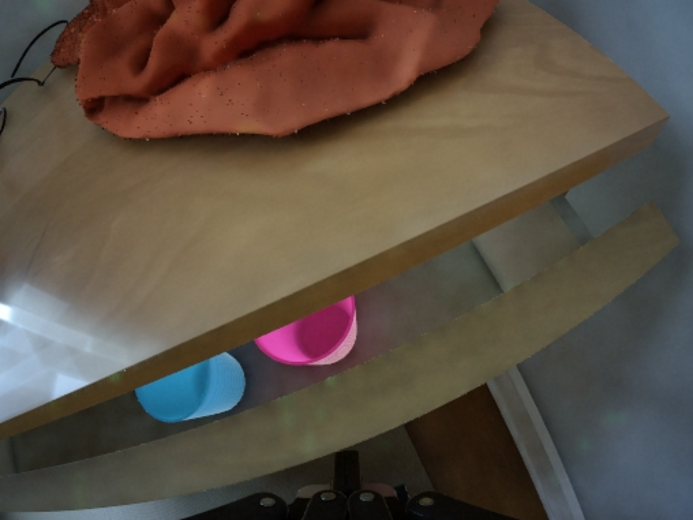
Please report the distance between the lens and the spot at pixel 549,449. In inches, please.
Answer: around 20.6 inches
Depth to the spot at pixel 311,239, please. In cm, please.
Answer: around 10.2 centimetres
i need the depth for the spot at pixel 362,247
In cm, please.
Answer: around 9.8 centimetres
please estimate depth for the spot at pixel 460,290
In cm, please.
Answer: around 30.4 centimetres
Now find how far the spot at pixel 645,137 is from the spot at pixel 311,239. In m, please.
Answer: around 0.152 metres
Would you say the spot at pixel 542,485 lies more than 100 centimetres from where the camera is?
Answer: no
